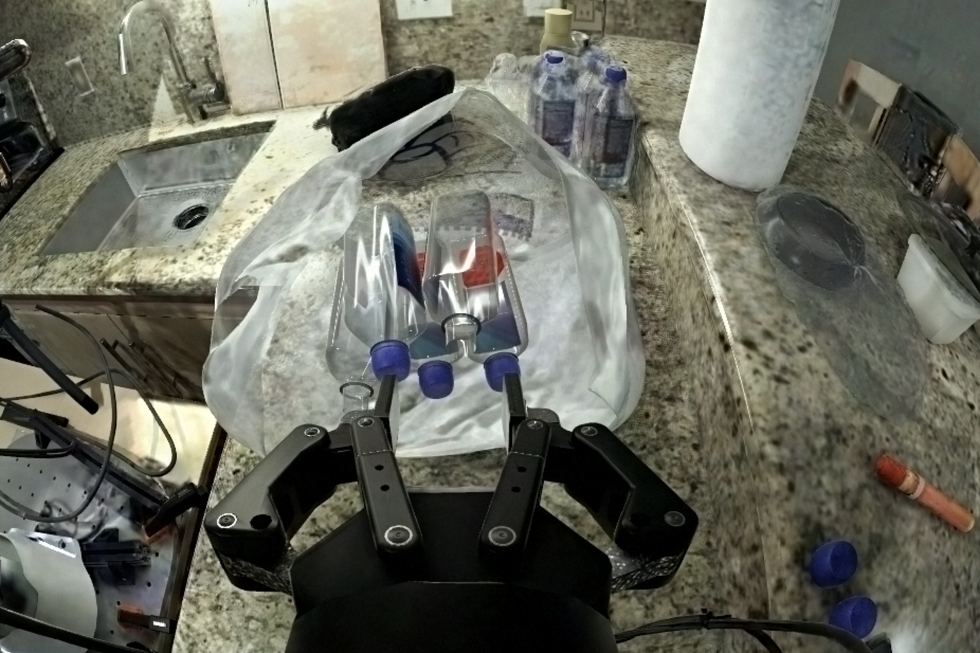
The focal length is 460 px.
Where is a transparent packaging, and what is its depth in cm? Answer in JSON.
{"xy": [865, 342], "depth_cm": 26.9}
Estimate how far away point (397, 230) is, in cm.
41.8
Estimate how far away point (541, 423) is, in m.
0.155
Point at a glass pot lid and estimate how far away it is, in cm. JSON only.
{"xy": [959, 254], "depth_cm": 25.6}
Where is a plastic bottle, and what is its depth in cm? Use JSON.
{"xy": [373, 273], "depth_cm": 38.2}
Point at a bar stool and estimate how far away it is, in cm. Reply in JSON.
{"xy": [950, 158], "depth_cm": 42.7}
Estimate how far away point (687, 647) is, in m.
0.264
